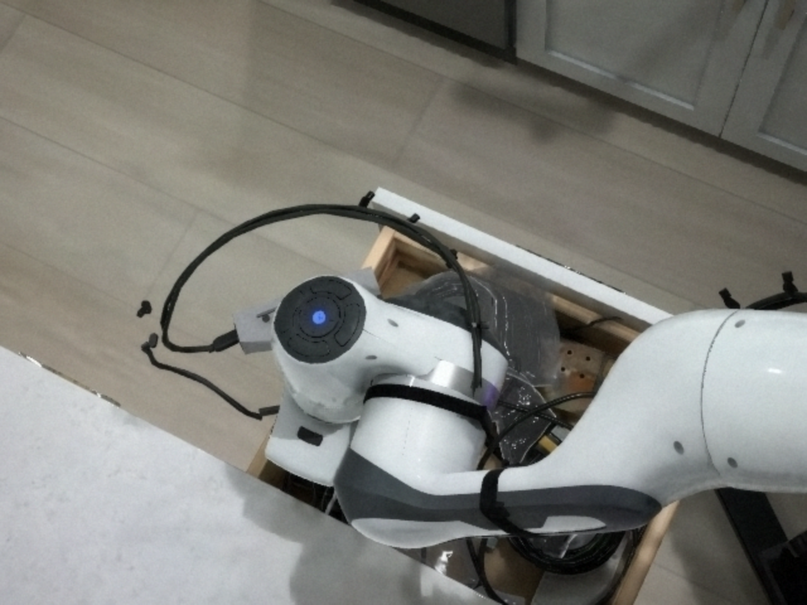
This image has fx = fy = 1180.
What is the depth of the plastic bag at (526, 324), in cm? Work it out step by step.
Real size ≈ 14.1 cm
Edge pixels: (505, 266), (548, 385)
Size in the image = √((548 − 505)² + (385 − 266)²) = 127 px
Distance from the camera = focal length × real size / size in the image = 1180 × 14.1 / 127 = 131.0 cm
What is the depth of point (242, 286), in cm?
223.4
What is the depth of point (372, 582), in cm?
109.5
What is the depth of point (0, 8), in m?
2.50
